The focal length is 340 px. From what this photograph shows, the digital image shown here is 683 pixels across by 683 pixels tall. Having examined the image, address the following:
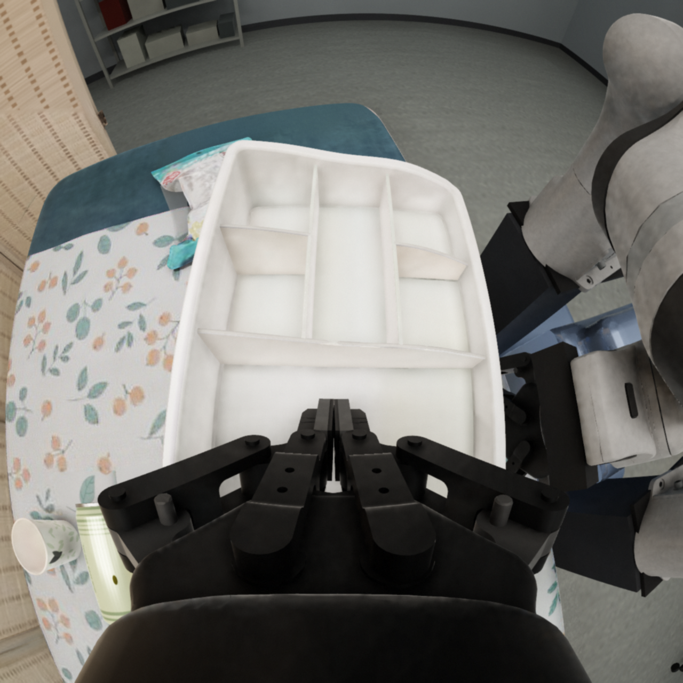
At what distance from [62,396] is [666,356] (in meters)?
0.59

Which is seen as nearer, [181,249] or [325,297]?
[325,297]

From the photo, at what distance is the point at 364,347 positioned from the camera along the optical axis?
0.16 meters

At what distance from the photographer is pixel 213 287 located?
0.529 feet

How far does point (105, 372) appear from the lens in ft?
1.22

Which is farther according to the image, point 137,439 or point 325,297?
point 137,439

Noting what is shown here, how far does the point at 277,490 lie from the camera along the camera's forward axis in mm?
74

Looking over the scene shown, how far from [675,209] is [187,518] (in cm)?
21.8

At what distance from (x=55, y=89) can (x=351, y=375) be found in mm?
861

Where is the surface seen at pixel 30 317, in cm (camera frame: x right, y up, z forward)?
(-50.6, 3.9, 39.5)

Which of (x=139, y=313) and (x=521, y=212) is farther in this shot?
(x=521, y=212)

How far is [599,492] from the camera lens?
46.1 cm

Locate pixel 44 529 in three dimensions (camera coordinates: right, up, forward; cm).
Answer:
(-33.7, -21.3, 24.4)

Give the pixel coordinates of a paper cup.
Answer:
(29, 541)

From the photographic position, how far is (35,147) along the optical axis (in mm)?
475

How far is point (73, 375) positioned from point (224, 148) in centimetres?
42.6

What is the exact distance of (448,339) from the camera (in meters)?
0.20

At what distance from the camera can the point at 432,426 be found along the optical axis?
18.0 cm
